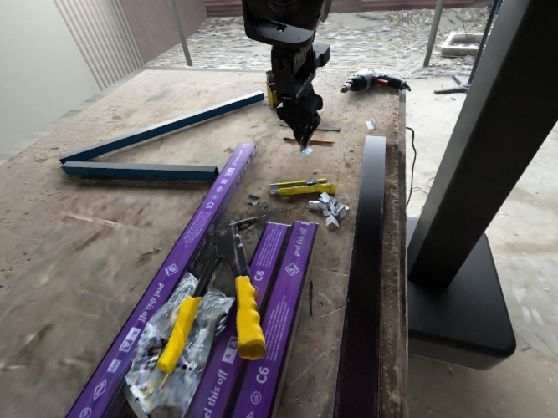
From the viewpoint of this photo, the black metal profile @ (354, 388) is 34.8 centimeters away.
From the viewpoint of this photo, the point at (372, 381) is 35.1 centimeters away.
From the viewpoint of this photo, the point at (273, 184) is 66.8 centimeters away.
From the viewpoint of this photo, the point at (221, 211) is 61.4 centimeters away.
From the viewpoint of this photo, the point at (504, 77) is 54.0 centimeters away.
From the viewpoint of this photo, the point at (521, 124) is 58.5 centimeters away.
